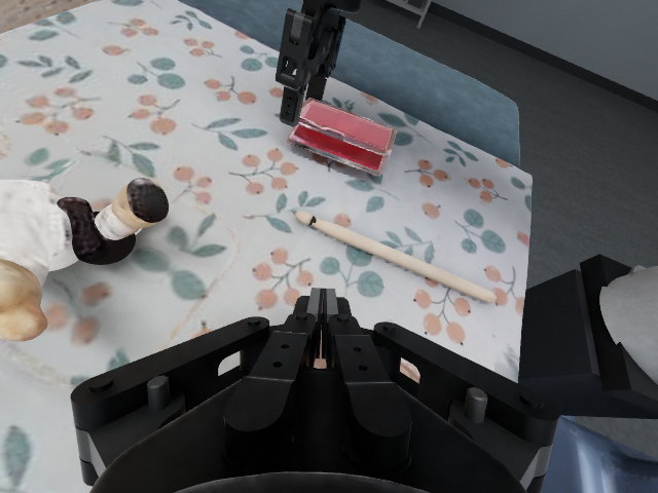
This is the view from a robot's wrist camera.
> i need the depth for the wooden stick seen at <434, 274>
A rough figure will do.
Roughly 31 centimetres
> If I'm looking through this camera, how far away is the red flat case seen at <314, 131>? A rough figure will do.
Roughly 36 centimetres
> For the log: distance between the red flat case seen at <314, 131> and the wooden stick seen at <434, 274>? A rough figure will do.
Roughly 23 centimetres
> How far away does pixel <313, 46> sit from the point where this was shot? A rough figure will do.
Roughly 28 centimetres
> Measure the straight-line distance from pixel <42, 93> to pixel <0, 109>. A rough figure will do.
Roughly 4 centimetres
> Say the depth of pixel <98, 377>. A rough figure will do.
Roughly 7 centimetres
> Work out how far pixel <151, 333> is from the camera's viewpoint. A rough figure will do.
Roughly 23 centimetres
> Range to pixel <42, 93>? A rough figure will do.
Roughly 33 centimetres
